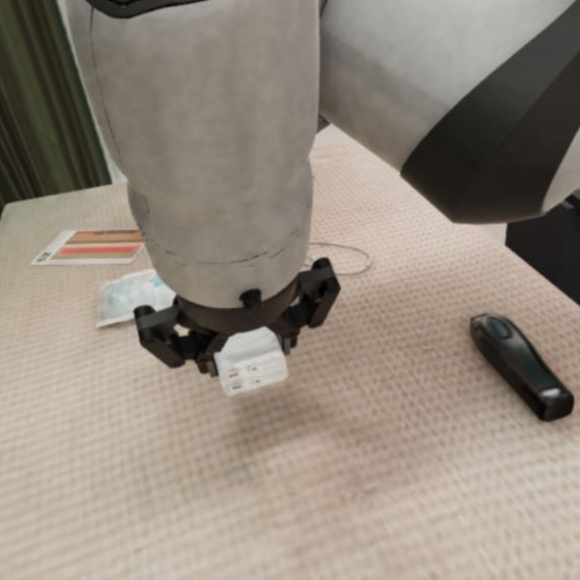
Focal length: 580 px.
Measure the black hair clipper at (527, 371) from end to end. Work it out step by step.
Physical span ≈ 11.4 cm
Opposite edges: (478, 316), (566, 416)
Apparent span = √((566 − 478)² + (416 − 316)²) = 133 px
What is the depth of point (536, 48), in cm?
19.3
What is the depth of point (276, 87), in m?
0.188
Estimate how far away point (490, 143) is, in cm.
20.2
